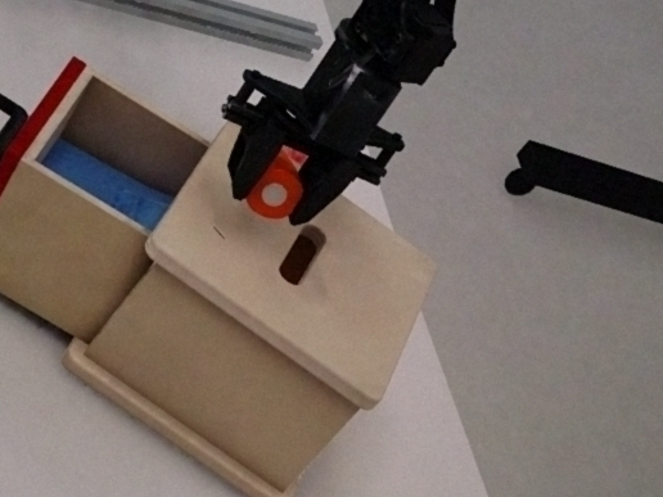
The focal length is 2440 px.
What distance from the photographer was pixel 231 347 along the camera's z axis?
4.432 feet

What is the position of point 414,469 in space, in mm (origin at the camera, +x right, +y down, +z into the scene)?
(51, 136, 1501)

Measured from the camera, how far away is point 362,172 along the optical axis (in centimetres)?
134.6

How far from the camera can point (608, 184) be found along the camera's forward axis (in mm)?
3223

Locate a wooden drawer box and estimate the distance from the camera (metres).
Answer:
(231, 371), 1.360 metres

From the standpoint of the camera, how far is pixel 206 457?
138.8 cm

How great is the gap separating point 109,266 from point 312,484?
0.623 feet

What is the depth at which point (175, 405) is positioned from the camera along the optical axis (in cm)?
138.3

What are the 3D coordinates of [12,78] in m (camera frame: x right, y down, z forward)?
(-0.202, -0.107, 1.535)

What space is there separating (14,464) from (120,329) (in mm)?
103

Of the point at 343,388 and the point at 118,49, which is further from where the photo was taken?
the point at 118,49

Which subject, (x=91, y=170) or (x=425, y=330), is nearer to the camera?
(x=91, y=170)

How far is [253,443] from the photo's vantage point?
1.383 metres

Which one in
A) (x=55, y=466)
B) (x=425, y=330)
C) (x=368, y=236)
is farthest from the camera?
(x=425, y=330)

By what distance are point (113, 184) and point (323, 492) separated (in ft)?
0.722

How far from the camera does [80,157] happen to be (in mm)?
1440

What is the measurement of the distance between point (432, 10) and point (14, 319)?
0.304 meters

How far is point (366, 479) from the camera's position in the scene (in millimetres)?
1469
